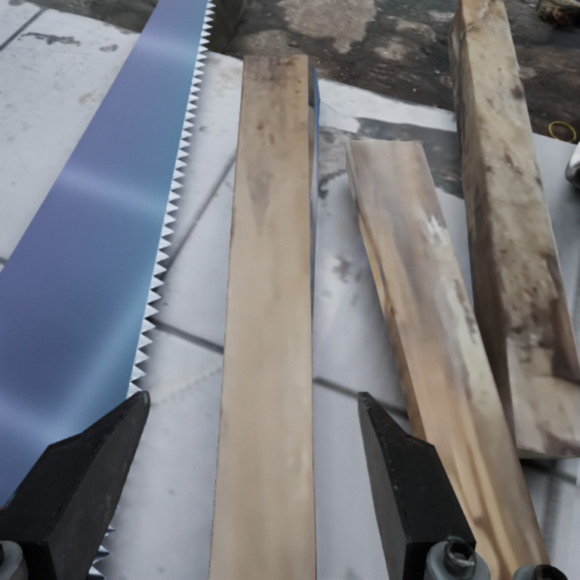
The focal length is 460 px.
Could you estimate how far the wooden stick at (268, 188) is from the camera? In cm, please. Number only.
19
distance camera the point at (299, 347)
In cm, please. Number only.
16
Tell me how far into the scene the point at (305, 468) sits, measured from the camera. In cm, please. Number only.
14
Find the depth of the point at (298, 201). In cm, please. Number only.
19
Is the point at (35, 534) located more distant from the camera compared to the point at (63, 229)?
Nope
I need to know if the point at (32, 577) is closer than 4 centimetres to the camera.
Nope
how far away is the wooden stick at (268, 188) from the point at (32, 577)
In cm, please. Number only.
15
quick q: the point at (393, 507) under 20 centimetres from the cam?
Yep
